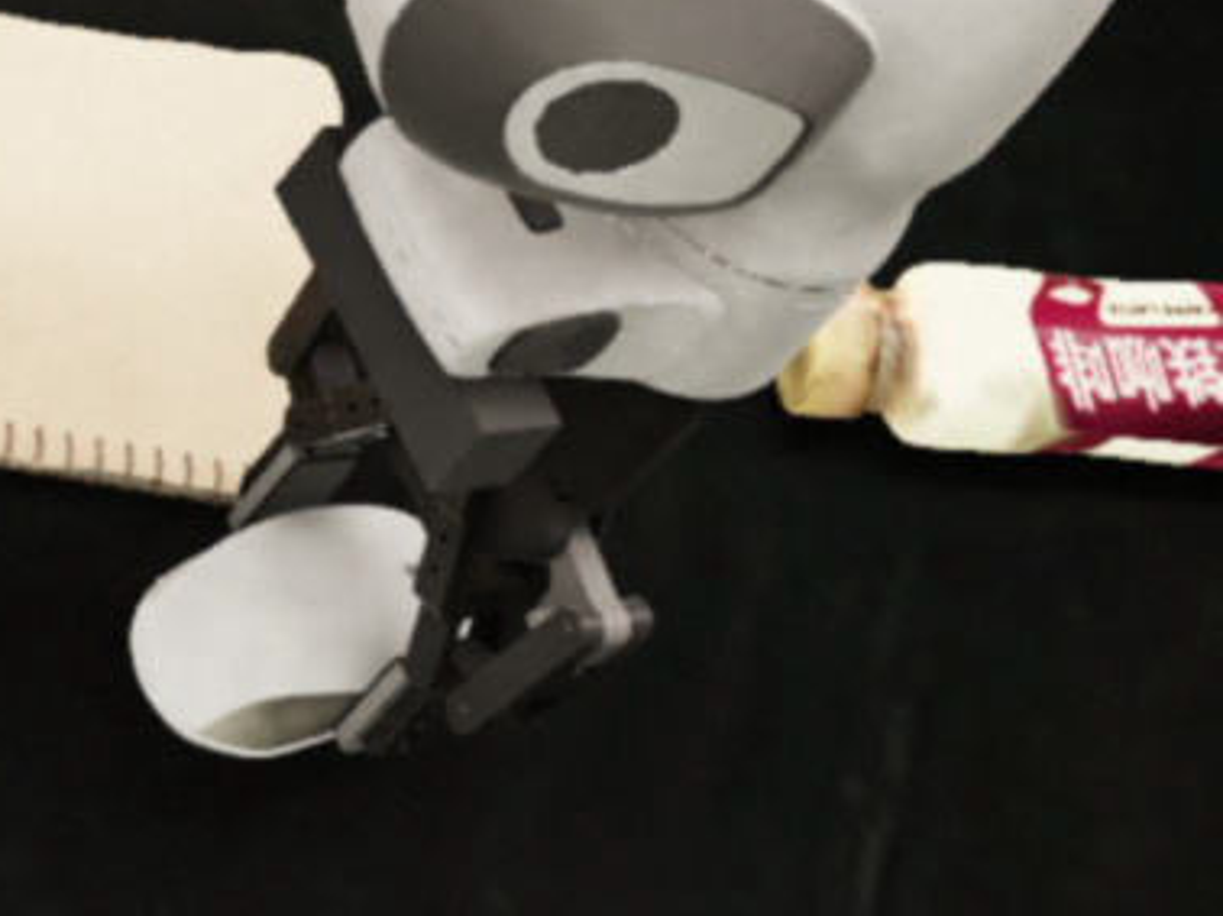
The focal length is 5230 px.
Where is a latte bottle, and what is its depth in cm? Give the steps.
Position in the image: (1140, 396)
Endpoints: (1042, 452), (1055, 275)
Apparent span = √((1055 − 1042)² + (452 − 275)²) = 177 px
True span ≈ 5.2 cm
Distance from the camera = focal length × true span / apparent span = 5230 × 5.2 / 177 = 153.6 cm
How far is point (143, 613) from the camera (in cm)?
138.0
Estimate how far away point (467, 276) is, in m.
1.211
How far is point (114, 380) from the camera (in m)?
1.473
